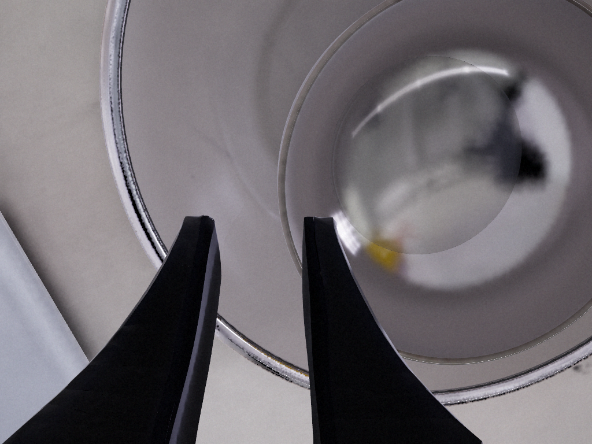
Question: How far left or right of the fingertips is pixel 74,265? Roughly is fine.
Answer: Just about 4 in to the left.

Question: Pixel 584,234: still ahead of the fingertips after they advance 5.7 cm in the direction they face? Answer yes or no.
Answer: yes

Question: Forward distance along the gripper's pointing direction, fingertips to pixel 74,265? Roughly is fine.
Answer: Roughly 4 in.

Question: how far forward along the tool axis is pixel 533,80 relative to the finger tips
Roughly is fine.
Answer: 5 in forward.

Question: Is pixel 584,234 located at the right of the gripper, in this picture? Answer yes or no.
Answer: yes

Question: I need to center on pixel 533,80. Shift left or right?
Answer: Right for pixel 533,80.

